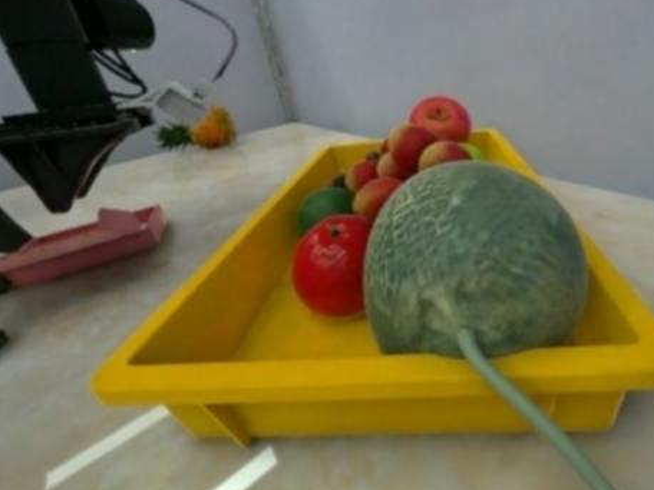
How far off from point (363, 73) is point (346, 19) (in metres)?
0.116

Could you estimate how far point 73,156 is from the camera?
15.19 inches

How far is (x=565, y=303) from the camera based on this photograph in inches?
4.46

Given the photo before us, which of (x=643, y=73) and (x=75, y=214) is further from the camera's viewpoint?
(x=75, y=214)

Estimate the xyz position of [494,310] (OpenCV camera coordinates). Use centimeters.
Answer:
(6.7, 2.4, 11.3)

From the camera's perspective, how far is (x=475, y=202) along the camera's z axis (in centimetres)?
12.1

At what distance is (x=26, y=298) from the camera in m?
0.422

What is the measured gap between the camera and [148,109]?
0.420m

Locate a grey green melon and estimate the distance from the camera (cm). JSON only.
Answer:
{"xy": [525, 278], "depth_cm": 11.0}

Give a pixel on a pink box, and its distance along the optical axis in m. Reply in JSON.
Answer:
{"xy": [125, 237], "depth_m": 0.439}

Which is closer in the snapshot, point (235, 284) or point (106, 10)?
point (235, 284)

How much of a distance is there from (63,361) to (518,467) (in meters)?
0.318

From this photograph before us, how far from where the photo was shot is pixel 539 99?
331 mm

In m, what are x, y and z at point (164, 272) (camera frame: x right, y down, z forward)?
(-0.146, 0.019, 0.395)

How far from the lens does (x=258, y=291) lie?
11.17 inches

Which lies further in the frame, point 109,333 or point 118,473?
point 109,333

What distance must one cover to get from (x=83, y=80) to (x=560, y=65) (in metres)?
0.505

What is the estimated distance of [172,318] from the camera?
0.212m

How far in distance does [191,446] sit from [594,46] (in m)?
0.479
